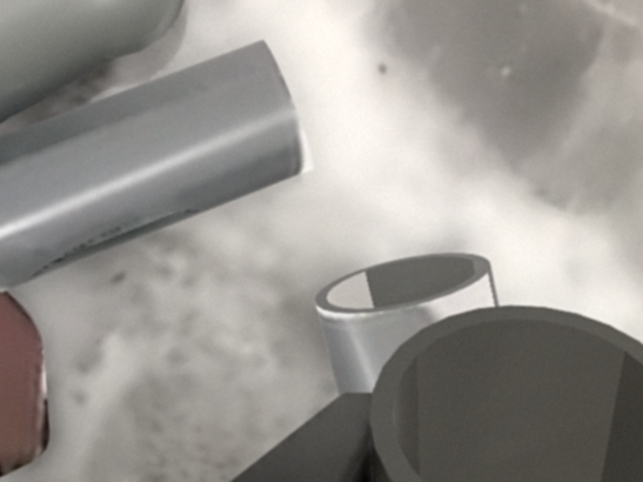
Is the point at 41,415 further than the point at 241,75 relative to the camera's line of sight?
Yes

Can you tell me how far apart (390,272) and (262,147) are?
0.045 metres

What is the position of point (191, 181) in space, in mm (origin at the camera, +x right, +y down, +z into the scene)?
(-21, -10, 155)

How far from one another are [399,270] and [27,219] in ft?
0.236

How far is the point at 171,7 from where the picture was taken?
15.2 cm

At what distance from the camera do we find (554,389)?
0.359 feet

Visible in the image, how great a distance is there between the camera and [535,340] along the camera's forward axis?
0.347 ft

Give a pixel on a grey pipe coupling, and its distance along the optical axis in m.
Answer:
(560, 421), 0.112 m

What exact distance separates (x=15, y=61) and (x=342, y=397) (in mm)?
78

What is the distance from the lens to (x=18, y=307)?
0.177 meters

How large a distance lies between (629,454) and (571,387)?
0.033 feet

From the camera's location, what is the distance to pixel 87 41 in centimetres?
14.9

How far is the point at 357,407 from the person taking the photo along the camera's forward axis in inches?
3.96

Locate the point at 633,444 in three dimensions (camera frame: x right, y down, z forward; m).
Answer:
(0.036, 0.024, 0.104)

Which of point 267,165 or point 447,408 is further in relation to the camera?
point 267,165

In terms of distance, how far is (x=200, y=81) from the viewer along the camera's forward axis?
155 mm

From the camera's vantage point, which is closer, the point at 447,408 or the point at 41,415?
the point at 447,408

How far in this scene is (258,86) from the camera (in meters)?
0.154
